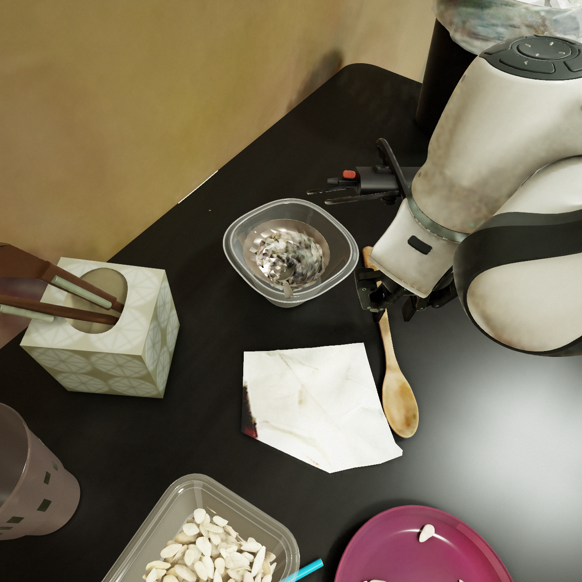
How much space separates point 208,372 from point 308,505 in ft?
0.651

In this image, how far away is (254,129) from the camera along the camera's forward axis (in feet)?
2.652

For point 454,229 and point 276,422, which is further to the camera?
point 276,422

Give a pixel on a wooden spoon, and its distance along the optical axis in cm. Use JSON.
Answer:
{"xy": [405, 414], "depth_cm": 51.0}

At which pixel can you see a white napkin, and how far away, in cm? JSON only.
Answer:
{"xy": [286, 414], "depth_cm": 50.0}

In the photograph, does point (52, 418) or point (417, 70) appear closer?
point (52, 418)

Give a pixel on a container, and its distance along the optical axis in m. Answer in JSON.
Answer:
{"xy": [284, 243], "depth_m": 0.618}

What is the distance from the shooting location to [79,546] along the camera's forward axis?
0.412 m

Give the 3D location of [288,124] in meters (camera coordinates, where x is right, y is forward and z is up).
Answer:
(-0.004, 0.849, 0.347)

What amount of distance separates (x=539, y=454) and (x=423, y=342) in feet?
0.622

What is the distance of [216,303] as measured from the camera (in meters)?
0.588

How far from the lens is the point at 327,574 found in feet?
1.363

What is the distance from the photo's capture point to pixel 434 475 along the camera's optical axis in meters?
0.478

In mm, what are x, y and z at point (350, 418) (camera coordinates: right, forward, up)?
(74, 502, -157)

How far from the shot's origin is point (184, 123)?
0.623 m

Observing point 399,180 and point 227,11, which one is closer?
point 399,180

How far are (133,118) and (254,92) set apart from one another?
288mm

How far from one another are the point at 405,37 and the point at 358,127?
723 mm

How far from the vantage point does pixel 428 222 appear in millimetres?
356

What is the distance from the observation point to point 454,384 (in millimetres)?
545
